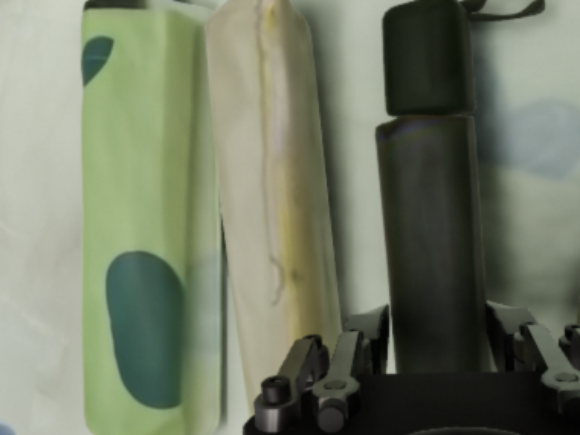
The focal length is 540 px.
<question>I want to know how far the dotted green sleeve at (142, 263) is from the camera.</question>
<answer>About 29.1cm from the camera.</answer>
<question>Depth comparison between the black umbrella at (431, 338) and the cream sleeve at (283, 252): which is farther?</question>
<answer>The cream sleeve is farther.</answer>
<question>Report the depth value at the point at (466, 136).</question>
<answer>Estimated at 19.6cm.</answer>
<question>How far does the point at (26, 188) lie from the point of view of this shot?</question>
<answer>It's 39.1cm away.</answer>
